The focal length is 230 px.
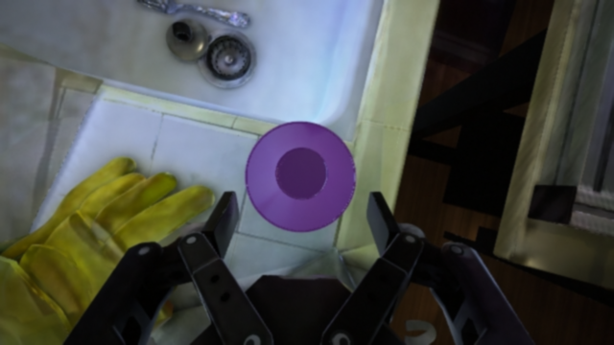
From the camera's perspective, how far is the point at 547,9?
1228mm

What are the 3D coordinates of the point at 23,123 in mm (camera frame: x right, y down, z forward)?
(-307, -54, 249)

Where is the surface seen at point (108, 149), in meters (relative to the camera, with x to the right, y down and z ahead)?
(-0.218, -0.025, 0.253)

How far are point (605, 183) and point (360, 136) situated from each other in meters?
0.232

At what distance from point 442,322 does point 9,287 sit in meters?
1.527

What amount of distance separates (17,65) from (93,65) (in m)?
0.165

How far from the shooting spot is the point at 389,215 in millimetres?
124

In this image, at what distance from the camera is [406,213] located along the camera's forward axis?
1185mm

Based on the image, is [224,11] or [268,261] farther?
[224,11]

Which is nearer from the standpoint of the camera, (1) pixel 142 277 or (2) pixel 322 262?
(1) pixel 142 277

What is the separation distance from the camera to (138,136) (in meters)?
0.254

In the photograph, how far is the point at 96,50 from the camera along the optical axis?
399 millimetres

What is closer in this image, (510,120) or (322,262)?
(322,262)

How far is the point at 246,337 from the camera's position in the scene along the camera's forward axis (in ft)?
0.219

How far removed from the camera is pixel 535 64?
14.03 inches

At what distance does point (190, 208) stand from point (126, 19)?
436 mm

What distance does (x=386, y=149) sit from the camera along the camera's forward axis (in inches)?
9.93
